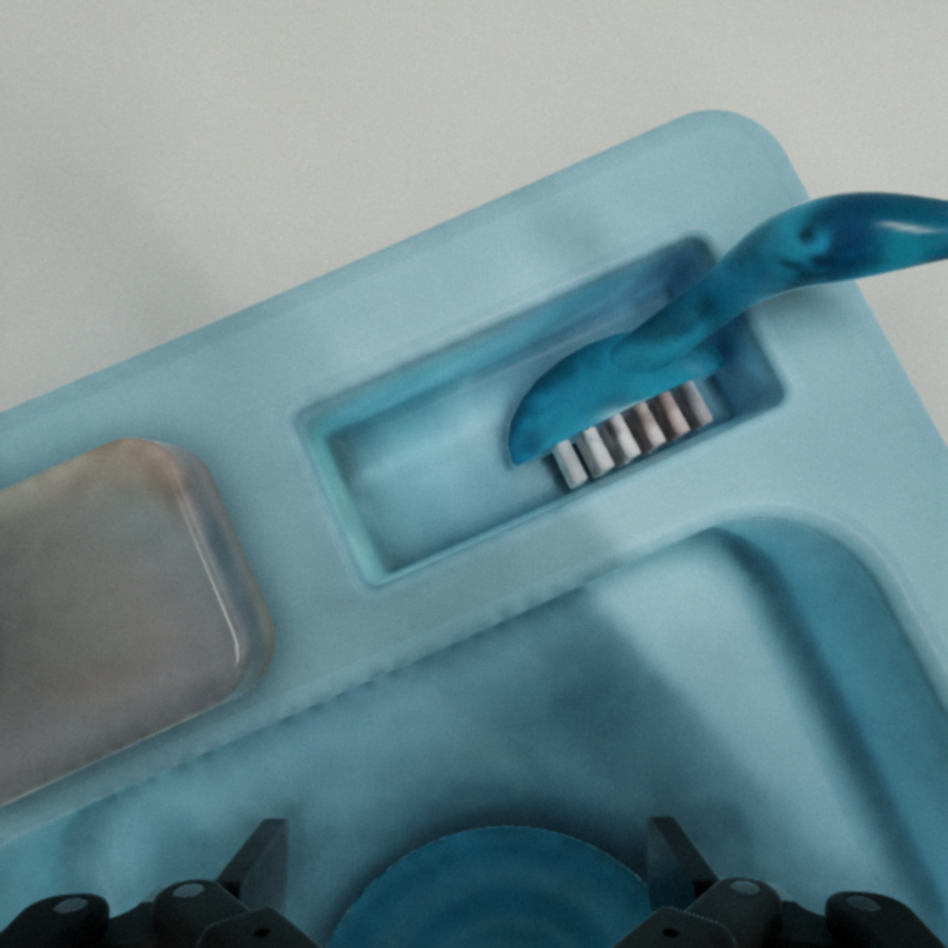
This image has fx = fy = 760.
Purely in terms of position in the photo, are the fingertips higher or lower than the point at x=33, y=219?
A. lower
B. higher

A.

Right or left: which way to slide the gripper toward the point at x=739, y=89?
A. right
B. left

A.

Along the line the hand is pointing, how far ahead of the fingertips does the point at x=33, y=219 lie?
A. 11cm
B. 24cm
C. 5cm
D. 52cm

C.

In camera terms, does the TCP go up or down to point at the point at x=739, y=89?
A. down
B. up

B.

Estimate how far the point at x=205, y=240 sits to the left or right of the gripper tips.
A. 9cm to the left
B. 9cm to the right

A.

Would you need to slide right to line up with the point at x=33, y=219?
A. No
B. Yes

A.

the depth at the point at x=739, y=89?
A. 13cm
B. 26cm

B.

